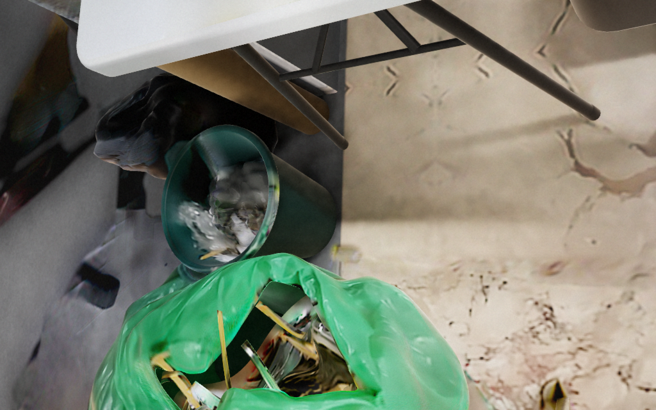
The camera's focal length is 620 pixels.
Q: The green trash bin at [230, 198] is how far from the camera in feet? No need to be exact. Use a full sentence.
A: The green trash bin at [230, 198] sits 4 ft from the camera.
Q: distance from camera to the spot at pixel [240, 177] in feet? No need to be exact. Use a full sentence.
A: The camera is separated from the spot at pixel [240, 177] by 4 ft.
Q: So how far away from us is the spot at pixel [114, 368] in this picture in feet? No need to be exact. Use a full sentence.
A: The camera is separated from the spot at pixel [114, 368] by 4 ft.
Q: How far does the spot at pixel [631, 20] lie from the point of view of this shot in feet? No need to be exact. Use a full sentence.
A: The spot at pixel [631, 20] has a depth from the camera of 4 ft.
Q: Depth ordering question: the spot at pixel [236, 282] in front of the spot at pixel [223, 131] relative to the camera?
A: yep
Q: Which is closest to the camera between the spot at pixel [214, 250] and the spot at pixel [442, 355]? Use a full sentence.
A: Of the spot at pixel [214, 250] and the spot at pixel [442, 355], the shallower in depth is the spot at pixel [442, 355].
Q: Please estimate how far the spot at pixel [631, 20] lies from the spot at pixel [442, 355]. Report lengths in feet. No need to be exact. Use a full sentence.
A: In the real scene, the spot at pixel [631, 20] and the spot at pixel [442, 355] are separated by 2 ft, point to point.
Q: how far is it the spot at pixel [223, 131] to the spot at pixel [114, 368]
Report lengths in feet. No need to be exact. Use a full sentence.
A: The distance of the spot at pixel [223, 131] from the spot at pixel [114, 368] is about 2 ft.
